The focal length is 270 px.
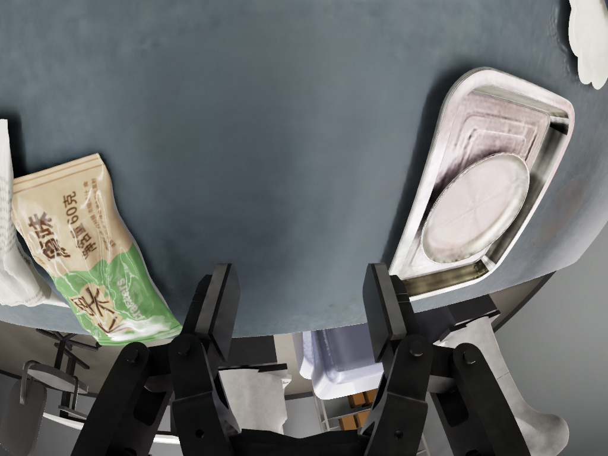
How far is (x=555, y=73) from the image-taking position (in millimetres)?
134

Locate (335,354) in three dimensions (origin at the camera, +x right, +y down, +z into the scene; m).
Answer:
(0.061, 0.244, 0.480)

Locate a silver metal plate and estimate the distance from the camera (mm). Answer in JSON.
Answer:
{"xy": [470, 228], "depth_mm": 244}

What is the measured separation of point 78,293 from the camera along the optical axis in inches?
5.71

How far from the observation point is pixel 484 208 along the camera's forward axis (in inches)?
8.92

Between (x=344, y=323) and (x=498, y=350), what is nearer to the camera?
(x=344, y=323)

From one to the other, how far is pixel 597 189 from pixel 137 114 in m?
0.63

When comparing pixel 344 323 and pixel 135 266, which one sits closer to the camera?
pixel 135 266

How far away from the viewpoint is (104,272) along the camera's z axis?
6.06 inches

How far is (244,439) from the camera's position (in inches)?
2.17

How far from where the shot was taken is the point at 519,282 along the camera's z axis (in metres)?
0.42

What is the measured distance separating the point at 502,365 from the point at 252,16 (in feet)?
2.15

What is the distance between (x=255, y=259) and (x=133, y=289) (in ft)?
0.34

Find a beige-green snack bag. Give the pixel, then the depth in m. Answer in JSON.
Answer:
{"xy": [101, 261], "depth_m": 0.153}

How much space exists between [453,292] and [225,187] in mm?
347

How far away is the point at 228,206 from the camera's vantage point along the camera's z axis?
17.7 cm

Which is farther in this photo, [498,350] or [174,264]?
[498,350]

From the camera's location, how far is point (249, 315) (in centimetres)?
27.6

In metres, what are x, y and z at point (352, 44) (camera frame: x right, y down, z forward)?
(0.026, -0.097, 0.120)
